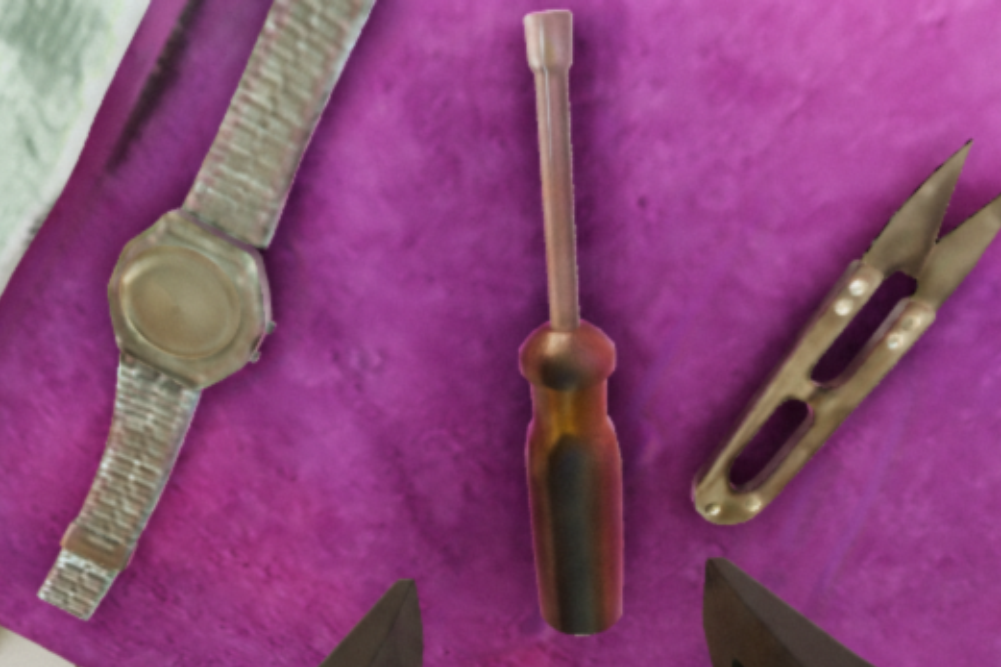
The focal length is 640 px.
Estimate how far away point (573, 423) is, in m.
0.131
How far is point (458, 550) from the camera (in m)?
0.170
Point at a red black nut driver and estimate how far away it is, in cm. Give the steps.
Position in the image: (577, 498)
Edges: (546, 11), (583, 636)
Span in pixels = √((583 - 546)² + (636 - 11)²) = 626 px
Actual span ≈ 13.0 cm
Depth = focal length × actual span / span in pixels = 640 × 13.0 / 626 = 13.3 cm
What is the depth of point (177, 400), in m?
0.147
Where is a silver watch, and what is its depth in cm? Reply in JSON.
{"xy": [181, 295], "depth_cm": 13.4}
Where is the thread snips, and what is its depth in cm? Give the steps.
Position in the image: (850, 389)
Edges: (818, 305), (891, 368)
Span in pixels = √((891 - 818)² + (368 - 305)²) = 96 px
Actual span ≈ 2.2 cm
Depth = focal length × actual span / span in pixels = 640 × 2.2 / 96 = 14.7 cm
